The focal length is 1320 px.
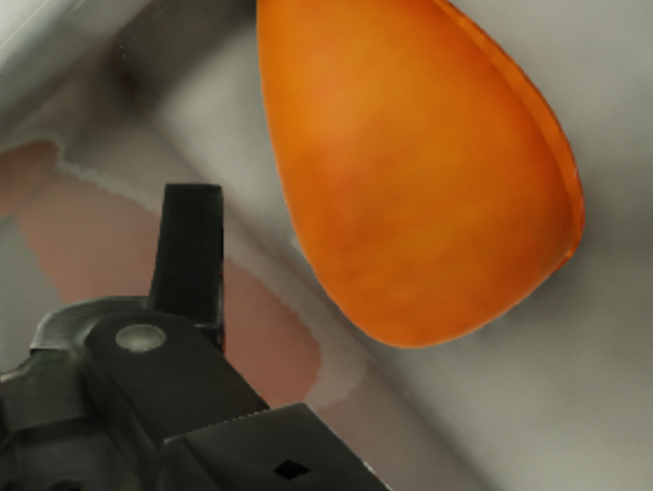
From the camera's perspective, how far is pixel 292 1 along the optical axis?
199mm

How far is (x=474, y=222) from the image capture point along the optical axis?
20.5cm

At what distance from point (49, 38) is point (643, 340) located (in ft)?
0.386

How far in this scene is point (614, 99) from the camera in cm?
20.7

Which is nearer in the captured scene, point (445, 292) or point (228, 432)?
point (228, 432)

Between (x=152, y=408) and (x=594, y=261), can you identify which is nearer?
(x=152, y=408)

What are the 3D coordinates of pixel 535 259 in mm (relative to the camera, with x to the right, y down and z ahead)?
(33, 2, 212)

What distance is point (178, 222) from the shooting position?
0.150 m

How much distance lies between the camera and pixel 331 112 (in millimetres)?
199

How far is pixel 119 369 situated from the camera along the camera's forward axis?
11.6cm

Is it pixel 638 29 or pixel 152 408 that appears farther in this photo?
pixel 638 29

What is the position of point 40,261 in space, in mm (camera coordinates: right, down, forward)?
(-43, 2, 196)

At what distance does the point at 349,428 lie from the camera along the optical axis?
0.744ft

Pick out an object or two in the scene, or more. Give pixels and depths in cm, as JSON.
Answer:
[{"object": "orange toy carrot", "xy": [467, 158], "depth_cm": 20.3}]

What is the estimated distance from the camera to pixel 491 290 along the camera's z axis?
8.24 inches

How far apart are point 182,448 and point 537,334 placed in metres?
0.140

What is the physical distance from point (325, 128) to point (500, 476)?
0.083 meters

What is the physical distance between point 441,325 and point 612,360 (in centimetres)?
3.7
